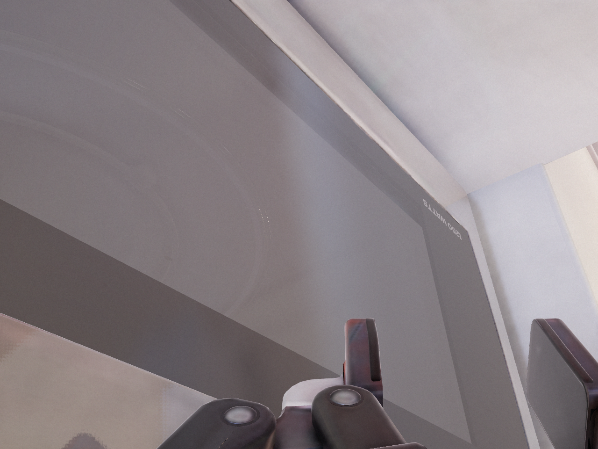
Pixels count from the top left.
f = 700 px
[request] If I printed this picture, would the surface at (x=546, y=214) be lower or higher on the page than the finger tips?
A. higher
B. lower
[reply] A
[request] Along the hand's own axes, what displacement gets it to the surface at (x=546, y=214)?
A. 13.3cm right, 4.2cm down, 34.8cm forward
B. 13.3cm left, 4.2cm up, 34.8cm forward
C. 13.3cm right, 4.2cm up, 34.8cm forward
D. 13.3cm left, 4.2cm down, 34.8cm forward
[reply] A
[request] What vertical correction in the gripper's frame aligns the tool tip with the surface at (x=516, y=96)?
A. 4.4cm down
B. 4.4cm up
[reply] B
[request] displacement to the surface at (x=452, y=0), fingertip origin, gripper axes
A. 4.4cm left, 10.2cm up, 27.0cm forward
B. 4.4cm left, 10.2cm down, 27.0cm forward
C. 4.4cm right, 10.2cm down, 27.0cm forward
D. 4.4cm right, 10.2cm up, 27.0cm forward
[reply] D
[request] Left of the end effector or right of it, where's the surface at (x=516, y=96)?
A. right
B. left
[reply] A
